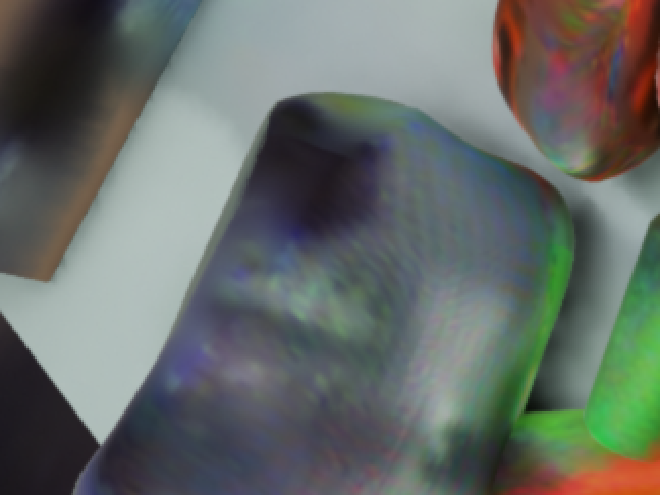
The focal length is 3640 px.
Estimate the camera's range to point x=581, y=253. 1.77m.
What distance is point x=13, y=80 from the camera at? 1.95m.
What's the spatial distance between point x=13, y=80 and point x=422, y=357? 0.36m.
